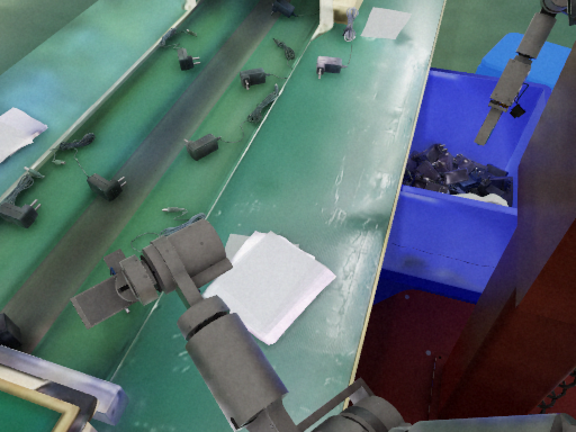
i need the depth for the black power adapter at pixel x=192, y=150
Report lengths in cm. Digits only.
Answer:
100.2
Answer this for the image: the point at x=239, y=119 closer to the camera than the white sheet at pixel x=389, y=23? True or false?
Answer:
True
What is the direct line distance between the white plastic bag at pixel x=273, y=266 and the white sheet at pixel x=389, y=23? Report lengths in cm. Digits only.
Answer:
93.4
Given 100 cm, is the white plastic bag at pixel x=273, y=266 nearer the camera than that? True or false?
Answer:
True
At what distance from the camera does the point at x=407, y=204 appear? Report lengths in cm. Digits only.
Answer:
108.3
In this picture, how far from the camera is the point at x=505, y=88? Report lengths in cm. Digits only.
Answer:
95.6
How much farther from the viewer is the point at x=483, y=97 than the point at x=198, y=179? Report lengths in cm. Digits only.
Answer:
36.7
